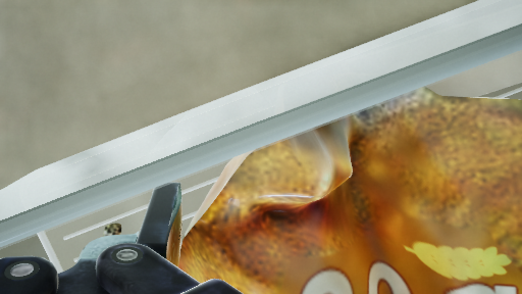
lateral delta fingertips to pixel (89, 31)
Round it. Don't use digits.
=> eight centimetres to the left
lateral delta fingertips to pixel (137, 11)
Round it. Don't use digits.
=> six centimetres to the left
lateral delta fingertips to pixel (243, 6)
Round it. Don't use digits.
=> two centimetres to the left
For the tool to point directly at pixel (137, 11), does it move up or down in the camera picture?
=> up
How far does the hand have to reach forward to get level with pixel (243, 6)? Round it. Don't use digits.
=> six centimetres
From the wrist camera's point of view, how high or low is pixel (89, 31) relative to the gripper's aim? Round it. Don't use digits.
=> four centimetres up
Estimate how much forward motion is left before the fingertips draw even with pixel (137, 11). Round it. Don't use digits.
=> six centimetres
